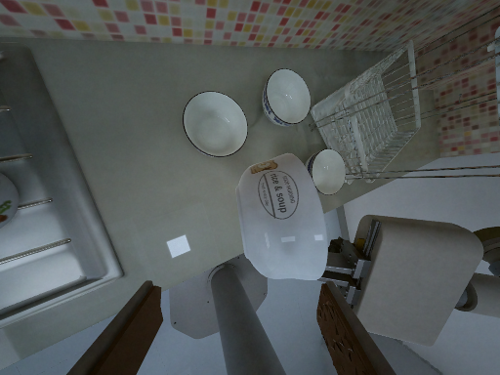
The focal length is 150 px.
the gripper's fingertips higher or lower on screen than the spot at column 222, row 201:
lower
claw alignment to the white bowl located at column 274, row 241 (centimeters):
2.5 to the right, 0.9 up
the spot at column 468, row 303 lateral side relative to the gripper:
right
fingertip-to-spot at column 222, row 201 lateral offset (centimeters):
7.5 to the left
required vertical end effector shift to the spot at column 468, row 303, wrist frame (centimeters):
8.2 down
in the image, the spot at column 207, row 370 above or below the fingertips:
below
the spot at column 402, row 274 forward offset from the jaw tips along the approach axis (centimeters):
6.4
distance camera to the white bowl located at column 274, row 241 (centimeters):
11.6
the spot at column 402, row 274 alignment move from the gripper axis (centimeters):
16.4 to the right, 4.8 down
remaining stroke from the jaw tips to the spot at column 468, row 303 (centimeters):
6.1
